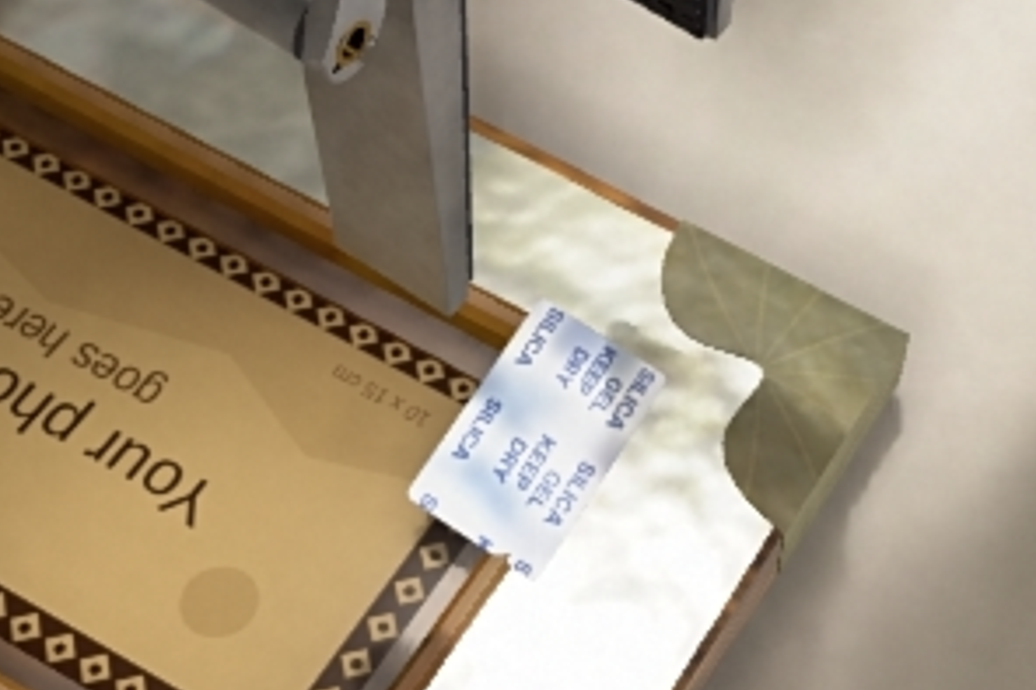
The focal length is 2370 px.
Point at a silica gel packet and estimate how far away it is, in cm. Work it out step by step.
Location: (477, 474)
Opposite edges: (470, 539), (605, 337)
Size in pixels = √((605 − 470)² + (539 − 337)²) = 243 px
True size ≈ 4.3 cm
Distance = focal length × true size ÷ size in pixels = 2370 × 4.3 ÷ 243 = 41.9 cm
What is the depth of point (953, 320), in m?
0.458
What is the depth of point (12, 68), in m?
0.449
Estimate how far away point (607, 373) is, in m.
0.417
